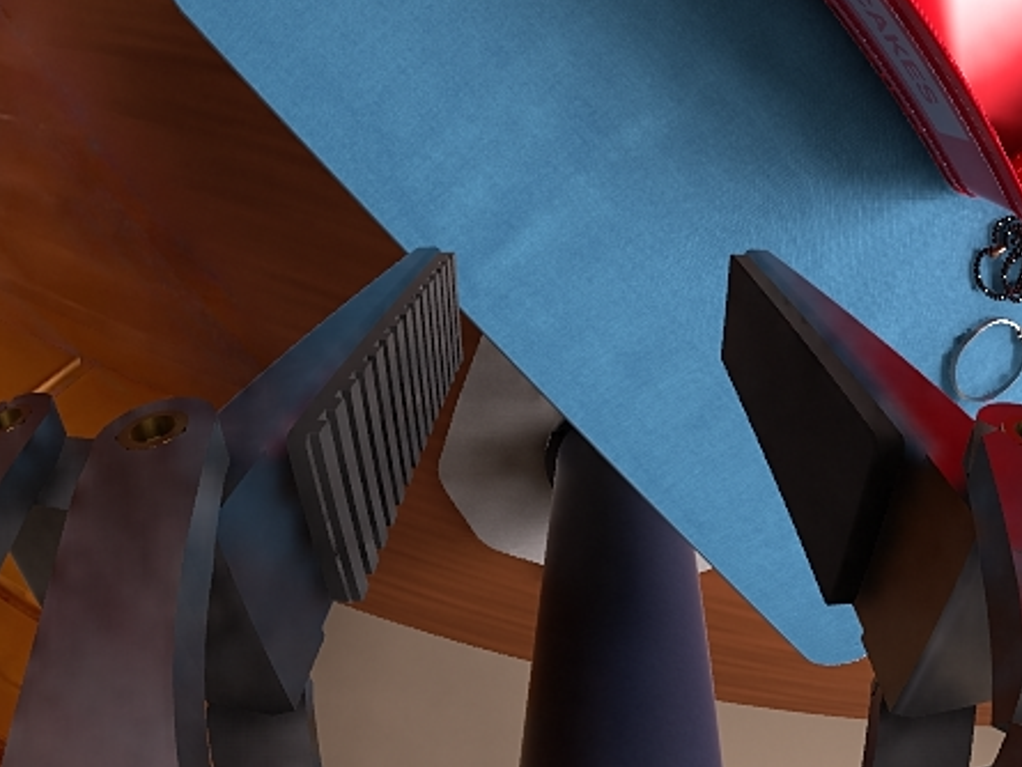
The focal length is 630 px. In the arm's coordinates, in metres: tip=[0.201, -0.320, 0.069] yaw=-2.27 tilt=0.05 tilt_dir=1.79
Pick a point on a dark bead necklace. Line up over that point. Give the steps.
Dark bead necklace: at (995, 253)
Where the gripper would land: (601, 167)
Offset right in the picture ≈ 0.189 m
Offset up in the picture ≈ -0.025 m
Picture right, in the arm's axes = (cos(yaw), sin(yaw)) = (cos(-2.27), sin(-2.27)) = (-0.644, -0.765)
Picture up, in the arm's axes = (-sin(yaw), cos(yaw)) = (0.765, -0.644)
Move = offset right × picture right + offset up × picture up = 0.189 × (-0.644, -0.765) + (-0.025) × (0.765, -0.644) = (-0.141, -0.128) m
Goal = tip + move = (0.201, -0.320) + (-0.141, -0.128) = (0.060, -0.448) m
Length of the move = √((-0.141)² + (-0.128)²) = 0.190 m
Already lined up (within 0.02 m)? 0.190 ≥ 0.02, so no
